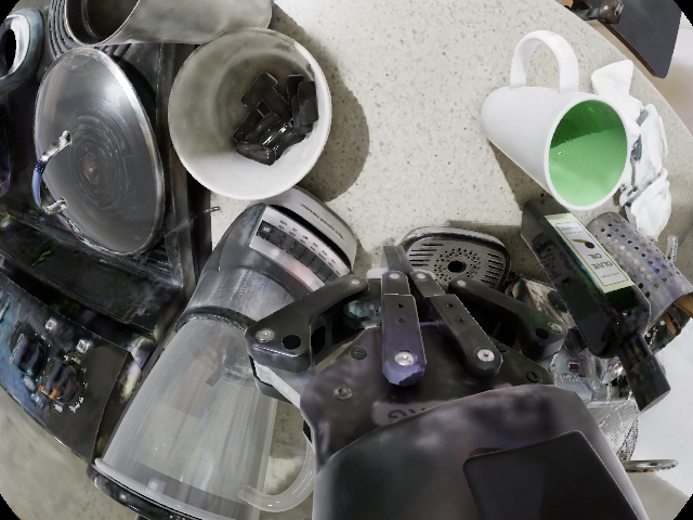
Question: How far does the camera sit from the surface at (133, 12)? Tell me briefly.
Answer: Roughly 74 mm from the viewpoint.

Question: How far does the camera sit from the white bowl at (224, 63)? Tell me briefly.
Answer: Roughly 217 mm from the viewpoint.

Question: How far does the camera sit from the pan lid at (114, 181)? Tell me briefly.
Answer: Roughly 244 mm from the viewpoint.

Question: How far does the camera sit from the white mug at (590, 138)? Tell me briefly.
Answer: Roughly 166 mm from the viewpoint.

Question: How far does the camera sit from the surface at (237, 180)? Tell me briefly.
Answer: Roughly 272 mm from the viewpoint.

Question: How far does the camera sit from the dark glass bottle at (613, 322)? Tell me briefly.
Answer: Roughly 153 mm from the viewpoint.

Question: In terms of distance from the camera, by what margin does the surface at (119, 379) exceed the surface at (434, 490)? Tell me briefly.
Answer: 195 mm.

